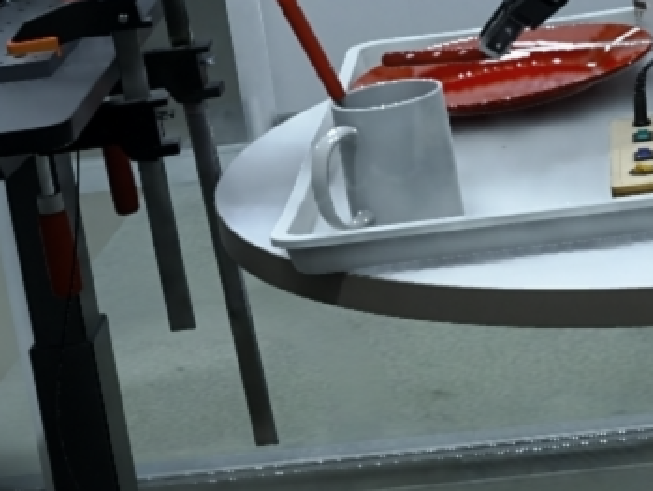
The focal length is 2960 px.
Input: How far apart, point to point, are the red handled knife near (406, 59) and the white mug near (406, 113), in metres?
Output: 0.23 m.
Input: Estimate depth: the red handled knife near (406, 59). Answer in metres.
Output: 2.29 m.
Input: How far does the camera sit from the white mug near (406, 113), in metres?
Output: 2.06 m.
